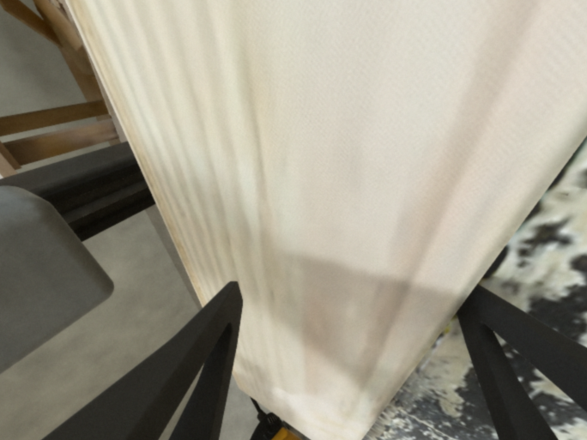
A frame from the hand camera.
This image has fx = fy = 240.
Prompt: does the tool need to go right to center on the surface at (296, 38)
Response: No

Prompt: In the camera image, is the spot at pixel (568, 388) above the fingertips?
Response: No.

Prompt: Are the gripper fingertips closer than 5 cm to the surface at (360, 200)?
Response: Yes

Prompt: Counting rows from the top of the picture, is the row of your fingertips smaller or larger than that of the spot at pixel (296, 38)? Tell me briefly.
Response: The row number is larger for the fingertips.

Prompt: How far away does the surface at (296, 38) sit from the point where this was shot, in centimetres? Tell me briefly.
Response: The camera is 6.8 cm from the surface at (296, 38).

